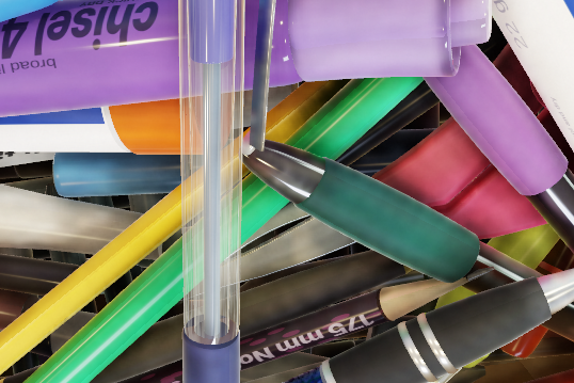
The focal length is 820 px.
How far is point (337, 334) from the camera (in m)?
0.16
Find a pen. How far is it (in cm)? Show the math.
Position in the image: (362, 216)
Opposite edges: (375, 250), (403, 193)
Size in the image = √((403 - 375)² + (250 - 193)²) = 64 px
Physical size ≈ 1.1 cm
Distance = focal length × physical size / size in the image = 820 × 1.1 / 64 = 14.1 cm
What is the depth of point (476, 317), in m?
0.14
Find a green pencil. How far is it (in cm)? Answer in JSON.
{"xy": [53, 378], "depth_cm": 16.0}
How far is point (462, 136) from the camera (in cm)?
15.5
